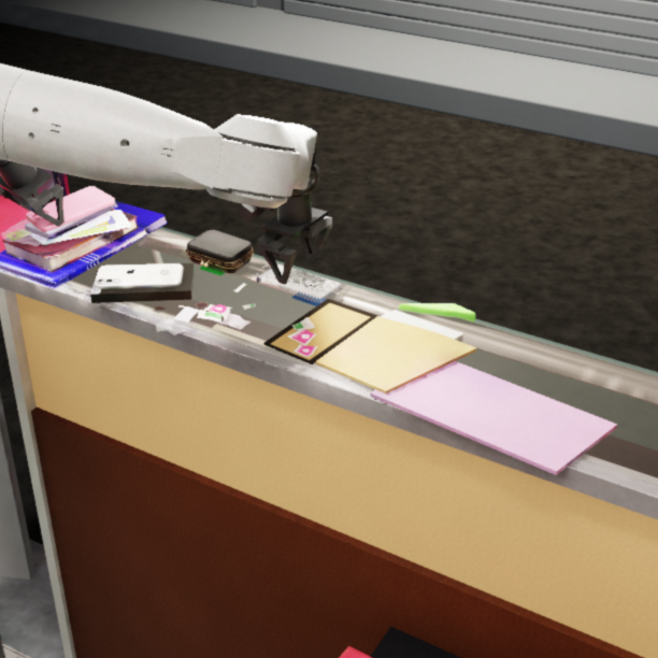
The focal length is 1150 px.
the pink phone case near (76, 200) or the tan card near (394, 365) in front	the tan card
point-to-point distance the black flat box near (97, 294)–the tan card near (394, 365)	0.54 m
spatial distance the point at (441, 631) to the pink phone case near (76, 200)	1.01 m
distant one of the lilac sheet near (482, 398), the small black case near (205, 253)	the small black case
